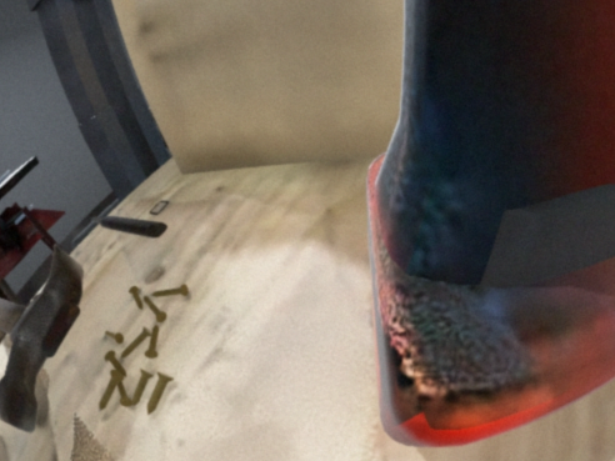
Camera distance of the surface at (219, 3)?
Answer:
0.132 m.
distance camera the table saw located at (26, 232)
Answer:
0.943 m.
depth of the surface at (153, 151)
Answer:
0.555 m.
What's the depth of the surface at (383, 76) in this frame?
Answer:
0.146 m.
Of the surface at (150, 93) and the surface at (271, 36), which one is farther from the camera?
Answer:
The surface at (150, 93).
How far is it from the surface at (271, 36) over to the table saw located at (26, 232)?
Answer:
1.579 m.
